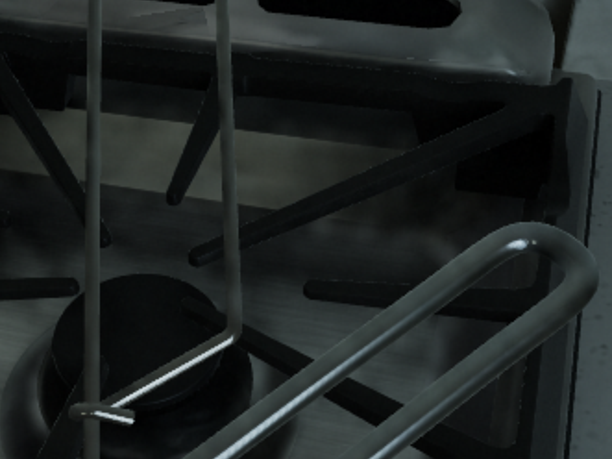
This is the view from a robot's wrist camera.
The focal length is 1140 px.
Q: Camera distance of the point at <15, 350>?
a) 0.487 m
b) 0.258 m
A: a) 0.487 m
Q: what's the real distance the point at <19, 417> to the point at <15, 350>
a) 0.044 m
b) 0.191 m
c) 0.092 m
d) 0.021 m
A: a) 0.044 m
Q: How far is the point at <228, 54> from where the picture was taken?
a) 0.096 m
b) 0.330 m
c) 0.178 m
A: c) 0.178 m
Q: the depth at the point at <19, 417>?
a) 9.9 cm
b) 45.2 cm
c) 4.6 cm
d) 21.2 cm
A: b) 45.2 cm
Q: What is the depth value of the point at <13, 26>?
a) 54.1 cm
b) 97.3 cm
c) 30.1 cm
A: a) 54.1 cm
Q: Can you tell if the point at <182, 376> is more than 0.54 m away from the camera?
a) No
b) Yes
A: a) No
